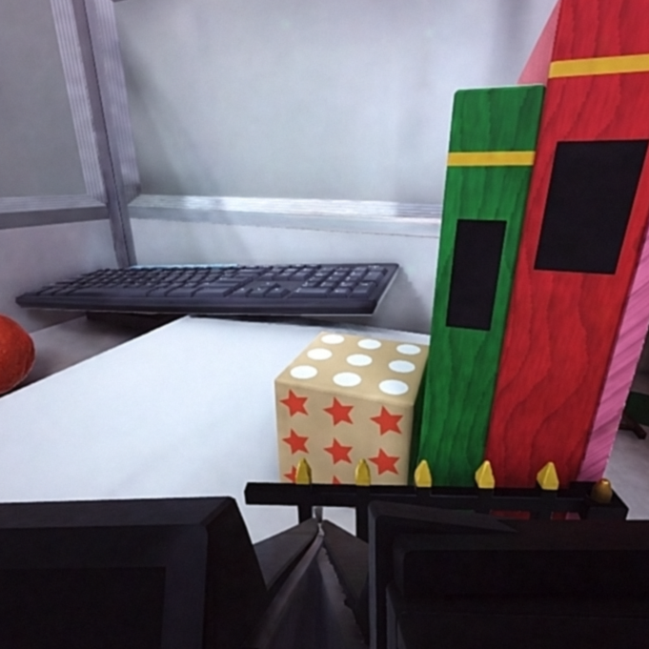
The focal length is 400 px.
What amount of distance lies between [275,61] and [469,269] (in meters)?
0.456

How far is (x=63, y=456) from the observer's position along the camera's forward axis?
0.202 metres

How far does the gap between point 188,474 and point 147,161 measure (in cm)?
52.3

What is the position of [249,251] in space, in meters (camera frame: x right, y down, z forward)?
(-0.100, -0.098, 0.529)

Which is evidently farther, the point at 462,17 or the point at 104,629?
the point at 462,17

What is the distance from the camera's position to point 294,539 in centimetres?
7.2

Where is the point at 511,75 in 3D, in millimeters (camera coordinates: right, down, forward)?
(173, -230, 366)

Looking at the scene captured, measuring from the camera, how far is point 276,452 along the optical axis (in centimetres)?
20.4

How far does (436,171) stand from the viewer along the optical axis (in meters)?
0.417

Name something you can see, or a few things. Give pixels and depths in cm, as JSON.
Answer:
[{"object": "black keyboard", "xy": [325, 280], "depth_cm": 39.4}]

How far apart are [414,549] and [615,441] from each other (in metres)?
0.230

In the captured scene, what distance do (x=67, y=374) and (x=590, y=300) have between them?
0.316m

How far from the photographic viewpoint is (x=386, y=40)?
0.399 m

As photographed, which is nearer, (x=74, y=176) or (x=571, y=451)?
(x=571, y=451)

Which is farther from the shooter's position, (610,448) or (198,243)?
(198,243)

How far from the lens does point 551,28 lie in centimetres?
9.2

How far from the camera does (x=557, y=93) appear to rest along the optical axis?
0.088 meters

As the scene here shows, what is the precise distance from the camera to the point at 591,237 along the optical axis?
95mm
